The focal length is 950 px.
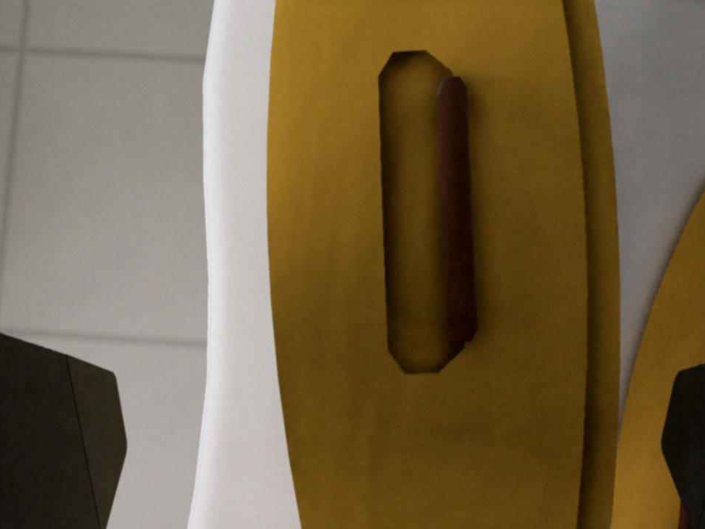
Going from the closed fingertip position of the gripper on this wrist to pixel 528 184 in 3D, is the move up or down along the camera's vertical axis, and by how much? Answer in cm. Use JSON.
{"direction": "up", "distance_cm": 1.9}

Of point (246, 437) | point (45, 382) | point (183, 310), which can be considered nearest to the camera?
point (45, 382)

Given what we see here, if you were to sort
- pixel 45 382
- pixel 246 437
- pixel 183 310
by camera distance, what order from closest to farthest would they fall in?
pixel 45 382 → pixel 246 437 → pixel 183 310

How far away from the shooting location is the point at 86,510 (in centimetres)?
9.8

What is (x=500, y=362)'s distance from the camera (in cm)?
9.7

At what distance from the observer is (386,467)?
96 mm

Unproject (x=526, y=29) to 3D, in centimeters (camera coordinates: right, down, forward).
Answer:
(1.8, -2.5, 10.0)

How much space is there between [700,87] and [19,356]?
199 millimetres

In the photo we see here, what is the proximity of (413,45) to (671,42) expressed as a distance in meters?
0.157

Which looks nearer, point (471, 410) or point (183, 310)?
point (471, 410)

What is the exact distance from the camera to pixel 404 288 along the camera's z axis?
4.00 inches

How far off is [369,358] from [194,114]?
942mm

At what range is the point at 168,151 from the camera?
100.6 cm

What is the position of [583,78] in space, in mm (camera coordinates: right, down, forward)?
(25, -20, 102)

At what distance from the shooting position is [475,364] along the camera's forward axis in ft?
0.319

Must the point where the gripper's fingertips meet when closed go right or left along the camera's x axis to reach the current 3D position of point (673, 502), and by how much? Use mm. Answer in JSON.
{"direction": "right", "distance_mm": 70}

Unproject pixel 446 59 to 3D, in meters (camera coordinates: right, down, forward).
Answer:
(0.010, -0.022, 0.100)

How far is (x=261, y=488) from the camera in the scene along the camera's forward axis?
0.230 meters

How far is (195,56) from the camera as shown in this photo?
3.330ft

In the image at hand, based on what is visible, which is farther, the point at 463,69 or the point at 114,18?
the point at 114,18

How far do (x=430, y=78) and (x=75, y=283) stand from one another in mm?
943

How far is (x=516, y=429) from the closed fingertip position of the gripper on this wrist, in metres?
0.019

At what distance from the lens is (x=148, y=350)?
986 mm

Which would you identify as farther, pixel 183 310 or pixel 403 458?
pixel 183 310

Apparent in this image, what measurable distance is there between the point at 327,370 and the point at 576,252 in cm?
2.8

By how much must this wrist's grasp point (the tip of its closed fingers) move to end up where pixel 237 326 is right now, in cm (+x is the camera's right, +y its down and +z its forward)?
(-3.3, 0.5, 12.5)

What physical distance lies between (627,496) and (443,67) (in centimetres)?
15.1
